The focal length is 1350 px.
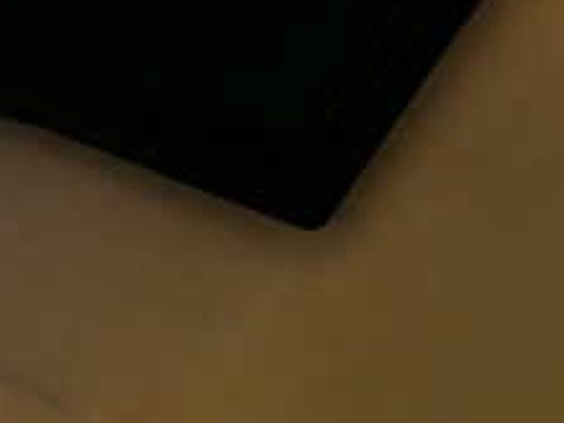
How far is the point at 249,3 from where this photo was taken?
1.537 ft

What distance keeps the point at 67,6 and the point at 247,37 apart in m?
0.074

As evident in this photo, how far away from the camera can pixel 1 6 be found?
19.68 inches

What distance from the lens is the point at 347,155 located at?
1.531ft

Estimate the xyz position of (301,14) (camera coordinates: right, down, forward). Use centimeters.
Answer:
(0.6, -6.7, 45.8)

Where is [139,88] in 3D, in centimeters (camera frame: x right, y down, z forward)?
(-4.9, -4.2, 46.6)

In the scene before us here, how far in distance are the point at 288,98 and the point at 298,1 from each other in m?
0.042

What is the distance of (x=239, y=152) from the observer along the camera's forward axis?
47.2 centimetres

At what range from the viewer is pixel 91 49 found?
18.79 inches

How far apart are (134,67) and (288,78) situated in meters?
0.058

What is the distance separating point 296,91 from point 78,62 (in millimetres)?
85

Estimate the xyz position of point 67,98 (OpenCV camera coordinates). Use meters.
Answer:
(-0.077, -0.041, 0.490)

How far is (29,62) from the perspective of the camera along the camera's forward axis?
0.487 metres

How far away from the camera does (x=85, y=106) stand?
49.0 centimetres

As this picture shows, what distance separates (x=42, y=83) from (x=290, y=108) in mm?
103

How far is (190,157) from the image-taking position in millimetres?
474

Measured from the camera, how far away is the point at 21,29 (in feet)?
1.607

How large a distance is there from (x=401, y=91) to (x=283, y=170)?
5.3cm
